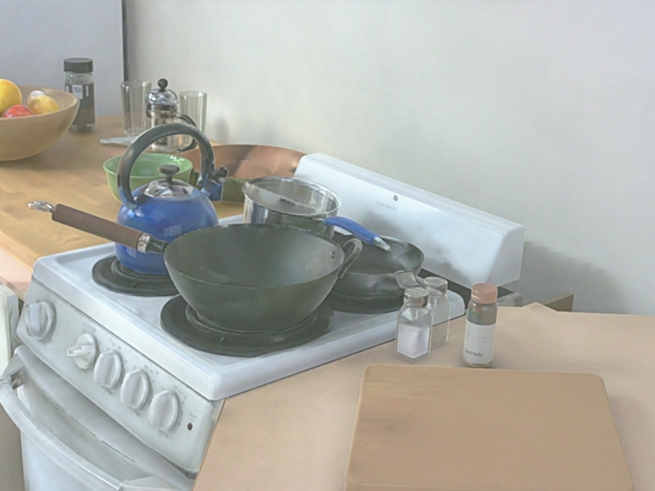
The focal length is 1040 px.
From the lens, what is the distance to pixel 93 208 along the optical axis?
1910 mm

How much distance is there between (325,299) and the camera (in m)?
1.50

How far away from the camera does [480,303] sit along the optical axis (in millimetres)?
1336

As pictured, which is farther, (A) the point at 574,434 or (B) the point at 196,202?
(B) the point at 196,202

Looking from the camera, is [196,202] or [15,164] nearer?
[196,202]

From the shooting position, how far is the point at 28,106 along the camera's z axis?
222.6cm

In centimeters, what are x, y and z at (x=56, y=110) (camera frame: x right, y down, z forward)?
(-57.9, -29.0, 223.6)

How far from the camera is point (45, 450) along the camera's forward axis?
1.39 m

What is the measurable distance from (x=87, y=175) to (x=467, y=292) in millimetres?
879

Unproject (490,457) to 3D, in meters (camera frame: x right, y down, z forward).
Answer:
(0.175, 0.227, 1.103)

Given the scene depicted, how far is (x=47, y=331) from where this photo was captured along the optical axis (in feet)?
5.05

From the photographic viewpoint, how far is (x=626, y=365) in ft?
4.56

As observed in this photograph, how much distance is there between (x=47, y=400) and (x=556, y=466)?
0.77 m

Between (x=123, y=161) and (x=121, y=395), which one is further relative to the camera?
(x=123, y=161)

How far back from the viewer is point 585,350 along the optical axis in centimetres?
142.8

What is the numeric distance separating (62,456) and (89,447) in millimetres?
62

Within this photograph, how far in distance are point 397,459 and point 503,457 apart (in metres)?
0.11
